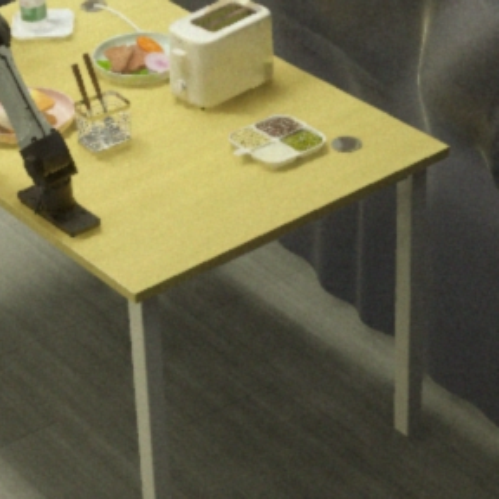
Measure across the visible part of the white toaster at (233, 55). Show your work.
Physical size ≈ 22.8 cm
Edges: (169, 55), (273, 55)
Apparent size = 273 - 169 = 104 px
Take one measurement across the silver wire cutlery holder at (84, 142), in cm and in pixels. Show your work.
Physical size ≈ 11.4 cm
Edges: (76, 127), (129, 119)
Apparent size = √((129 - 76)² + (127 - 119)²) = 54 px
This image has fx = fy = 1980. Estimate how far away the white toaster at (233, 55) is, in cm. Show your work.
Distance from the camera = focal length · physical size / apparent size = 1980 · 22.8 / 104 = 434.1 cm
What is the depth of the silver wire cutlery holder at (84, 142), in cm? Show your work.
Distance from the camera = focal length · physical size / apparent size = 1980 · 11.4 / 54 = 418.0 cm
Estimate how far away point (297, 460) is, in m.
4.33
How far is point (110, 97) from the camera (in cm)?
426.8
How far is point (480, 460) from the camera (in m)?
4.28
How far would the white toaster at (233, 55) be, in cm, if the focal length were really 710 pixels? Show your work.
Distance from the camera = focal length · physical size / apparent size = 710 · 22.8 / 104 = 155.7 cm
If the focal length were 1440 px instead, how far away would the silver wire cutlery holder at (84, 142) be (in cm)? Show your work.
Distance from the camera = focal length · physical size / apparent size = 1440 · 11.4 / 54 = 304.0 cm
